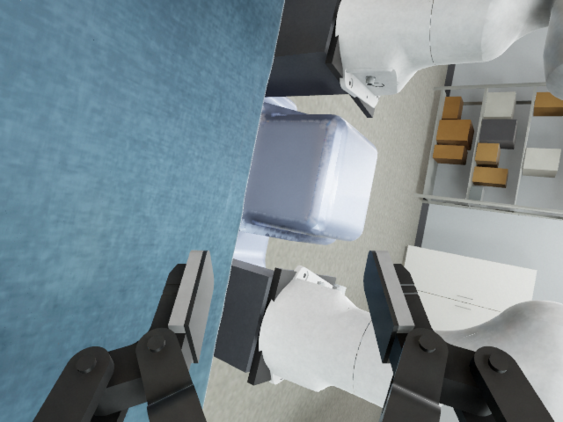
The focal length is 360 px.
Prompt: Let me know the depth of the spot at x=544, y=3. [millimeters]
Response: around 476 mm

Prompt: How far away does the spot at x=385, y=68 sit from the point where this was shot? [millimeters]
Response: around 569 mm

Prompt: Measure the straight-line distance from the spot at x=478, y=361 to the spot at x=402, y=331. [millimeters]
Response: around 22 mm

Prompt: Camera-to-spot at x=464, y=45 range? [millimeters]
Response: around 502 mm

